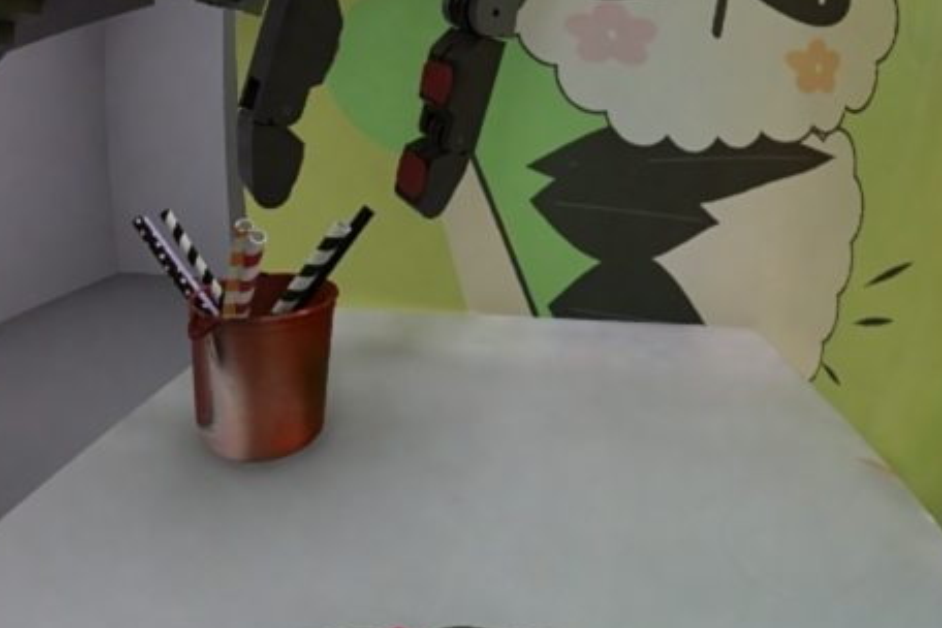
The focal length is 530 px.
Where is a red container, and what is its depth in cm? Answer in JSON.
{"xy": [271, 381], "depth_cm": 31.7}
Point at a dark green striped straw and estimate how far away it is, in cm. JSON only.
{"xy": [290, 302], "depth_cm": 31.0}
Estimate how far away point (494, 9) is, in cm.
32.4
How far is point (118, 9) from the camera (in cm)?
28.3
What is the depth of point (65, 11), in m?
0.260
